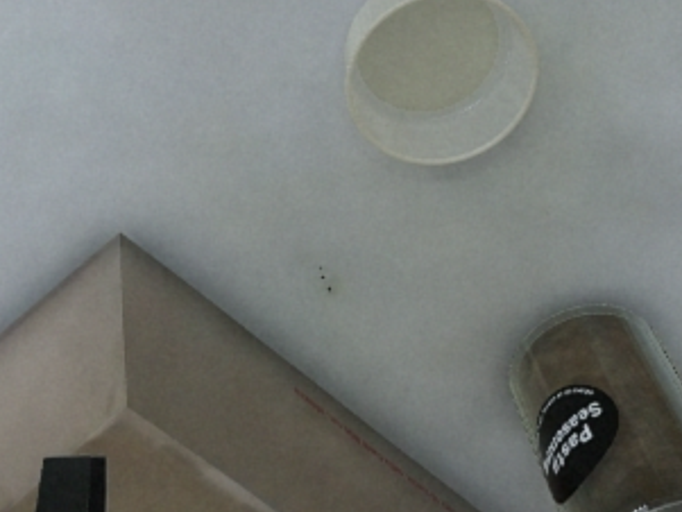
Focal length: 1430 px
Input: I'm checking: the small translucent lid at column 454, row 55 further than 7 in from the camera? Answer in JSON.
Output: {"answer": true}
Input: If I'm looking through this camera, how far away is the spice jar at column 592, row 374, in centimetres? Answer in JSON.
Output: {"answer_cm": 37.5}
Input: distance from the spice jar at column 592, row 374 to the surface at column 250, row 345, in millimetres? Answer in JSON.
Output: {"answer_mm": 89}
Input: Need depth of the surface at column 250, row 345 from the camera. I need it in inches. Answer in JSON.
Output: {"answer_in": 15.2}
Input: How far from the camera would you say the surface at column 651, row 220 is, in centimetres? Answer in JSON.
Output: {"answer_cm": 39.1}
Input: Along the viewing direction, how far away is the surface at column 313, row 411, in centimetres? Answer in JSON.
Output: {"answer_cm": 38.9}
